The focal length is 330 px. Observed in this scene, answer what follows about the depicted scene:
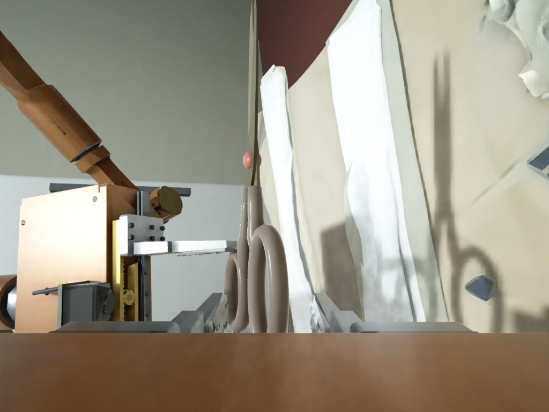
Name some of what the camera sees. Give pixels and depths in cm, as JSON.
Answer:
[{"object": "brown handled scissors", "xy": [257, 235], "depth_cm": 17.5}, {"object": "small navy scrap", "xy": [483, 284], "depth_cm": 22.3}]

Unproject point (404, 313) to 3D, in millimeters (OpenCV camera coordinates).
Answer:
(110, 91, 276)

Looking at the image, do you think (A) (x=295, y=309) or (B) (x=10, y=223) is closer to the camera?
(A) (x=295, y=309)

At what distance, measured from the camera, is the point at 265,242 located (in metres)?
0.17

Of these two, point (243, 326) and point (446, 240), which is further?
point (446, 240)

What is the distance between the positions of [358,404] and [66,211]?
247 mm

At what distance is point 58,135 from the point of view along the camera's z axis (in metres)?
0.53

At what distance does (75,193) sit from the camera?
23.0 cm

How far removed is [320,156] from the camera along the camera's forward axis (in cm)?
40.7

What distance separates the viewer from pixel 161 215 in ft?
1.83

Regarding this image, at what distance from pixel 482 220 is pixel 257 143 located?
0.16 meters

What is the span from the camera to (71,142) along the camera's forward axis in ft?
1.77

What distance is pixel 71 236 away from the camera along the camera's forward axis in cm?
22.6

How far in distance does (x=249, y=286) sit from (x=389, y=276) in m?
0.16

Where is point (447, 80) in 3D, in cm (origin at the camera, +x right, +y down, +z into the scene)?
(13.1, -9.5, 24.8)

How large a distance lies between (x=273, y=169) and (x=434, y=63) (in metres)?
0.30

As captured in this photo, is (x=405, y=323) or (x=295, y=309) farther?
(x=295, y=309)

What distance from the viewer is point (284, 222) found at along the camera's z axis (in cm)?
48.5
